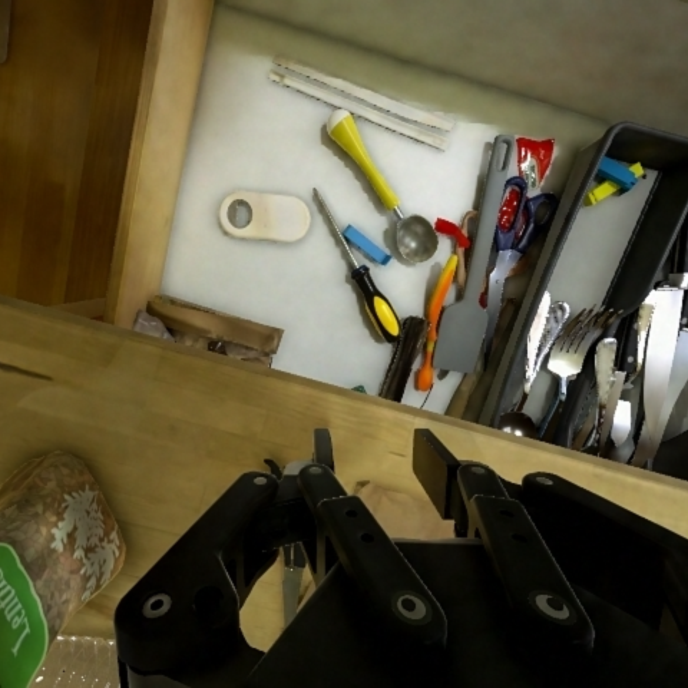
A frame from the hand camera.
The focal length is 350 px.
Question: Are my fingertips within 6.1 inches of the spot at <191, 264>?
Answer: No

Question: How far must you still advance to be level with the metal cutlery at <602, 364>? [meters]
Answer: The metal cutlery at <602, 364>: 0.239 meters.

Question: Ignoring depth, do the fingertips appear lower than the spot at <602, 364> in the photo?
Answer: Yes.

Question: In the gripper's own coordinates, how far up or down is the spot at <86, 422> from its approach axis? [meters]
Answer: You'd move 0.019 meters down.

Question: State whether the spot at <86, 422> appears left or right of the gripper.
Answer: Looks like left.

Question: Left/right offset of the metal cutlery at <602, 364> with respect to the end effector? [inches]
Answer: From here, 12.4 inches right.

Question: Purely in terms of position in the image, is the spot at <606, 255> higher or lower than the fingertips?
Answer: The spot at <606, 255> is higher in the image.

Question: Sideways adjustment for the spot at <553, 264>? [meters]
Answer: That's 0.225 meters right.

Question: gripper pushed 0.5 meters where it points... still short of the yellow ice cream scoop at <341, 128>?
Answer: No

